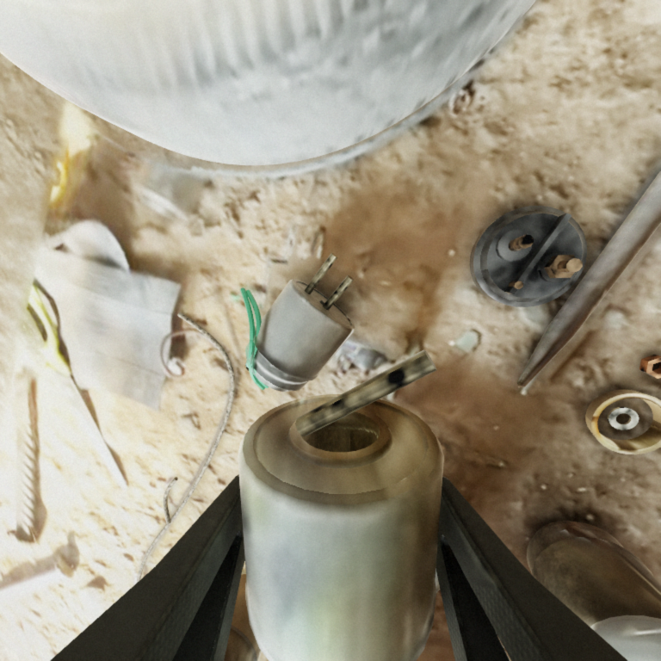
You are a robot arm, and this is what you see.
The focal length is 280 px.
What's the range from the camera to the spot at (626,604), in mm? Roughly 153 mm from the viewpoint.
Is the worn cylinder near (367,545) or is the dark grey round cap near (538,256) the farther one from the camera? It would be the dark grey round cap.
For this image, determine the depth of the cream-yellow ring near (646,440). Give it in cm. Approximately 19.2 cm.
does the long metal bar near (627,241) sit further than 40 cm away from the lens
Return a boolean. False
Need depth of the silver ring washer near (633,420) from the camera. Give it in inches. I'd say 7.7 in.
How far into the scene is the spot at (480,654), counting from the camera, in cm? The depth is 6.5 cm.
